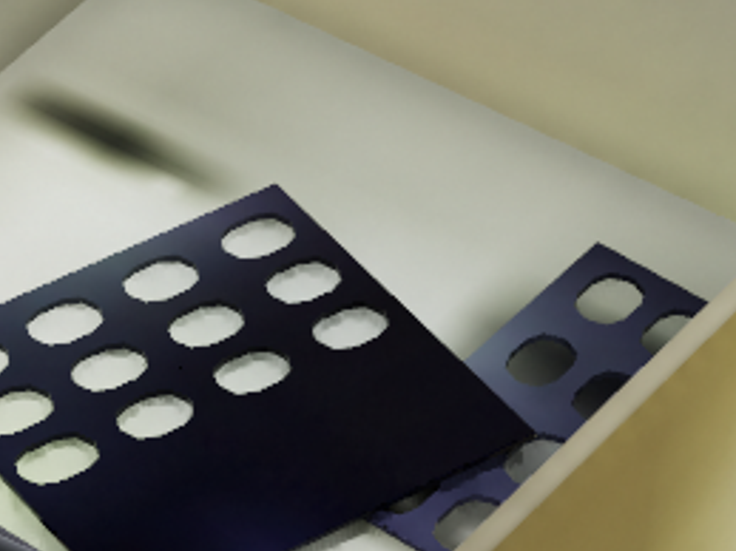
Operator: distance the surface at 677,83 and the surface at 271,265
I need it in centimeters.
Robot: 4.5 cm
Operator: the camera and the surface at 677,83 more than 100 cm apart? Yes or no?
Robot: no
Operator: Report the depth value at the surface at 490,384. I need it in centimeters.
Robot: 55.3 cm
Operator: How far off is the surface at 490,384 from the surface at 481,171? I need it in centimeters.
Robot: 3.3 cm
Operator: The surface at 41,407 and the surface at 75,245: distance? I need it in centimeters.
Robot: 2.4 cm
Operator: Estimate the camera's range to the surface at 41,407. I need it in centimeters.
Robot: 54.8 cm
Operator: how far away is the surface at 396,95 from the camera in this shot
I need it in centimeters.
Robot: 58.5 cm
